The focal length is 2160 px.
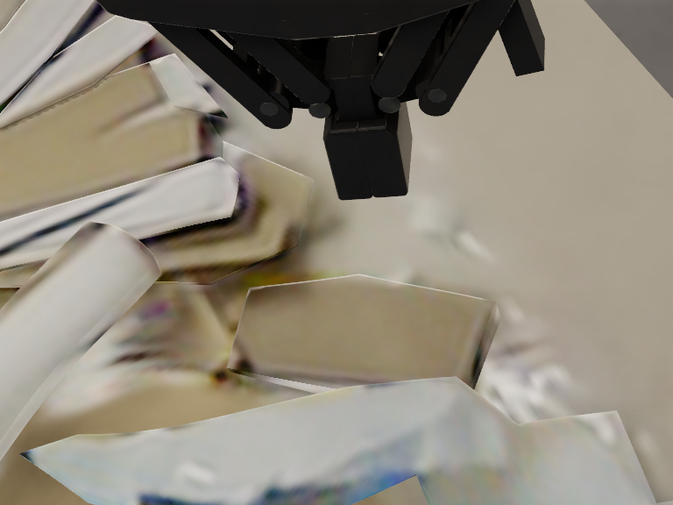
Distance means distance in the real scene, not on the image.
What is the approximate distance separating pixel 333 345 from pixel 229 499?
7.4cm

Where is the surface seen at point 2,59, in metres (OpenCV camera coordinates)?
(-0.099, -0.057, 0.636)

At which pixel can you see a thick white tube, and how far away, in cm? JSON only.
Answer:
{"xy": [71, 288], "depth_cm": 53.5}

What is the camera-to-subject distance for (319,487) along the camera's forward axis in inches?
19.21

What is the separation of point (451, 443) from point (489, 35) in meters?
0.111

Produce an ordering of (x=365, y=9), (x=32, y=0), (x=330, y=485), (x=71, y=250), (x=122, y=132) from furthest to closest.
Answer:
(x=32, y=0) → (x=122, y=132) → (x=71, y=250) → (x=330, y=485) → (x=365, y=9)

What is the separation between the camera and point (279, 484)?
49.2cm

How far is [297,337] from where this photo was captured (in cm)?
56.2

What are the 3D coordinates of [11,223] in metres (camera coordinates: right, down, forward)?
(-0.088, -0.008, 0.585)

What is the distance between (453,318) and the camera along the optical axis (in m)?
0.552

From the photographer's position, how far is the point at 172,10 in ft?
1.355

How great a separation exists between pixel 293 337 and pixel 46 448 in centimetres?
8.1

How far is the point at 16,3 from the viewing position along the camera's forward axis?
2.194 ft

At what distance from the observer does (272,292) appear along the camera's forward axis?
575 mm

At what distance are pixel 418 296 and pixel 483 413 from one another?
0.232ft

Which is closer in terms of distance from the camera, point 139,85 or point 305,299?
point 305,299

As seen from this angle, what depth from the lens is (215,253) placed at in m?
0.581

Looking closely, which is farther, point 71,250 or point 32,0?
point 32,0
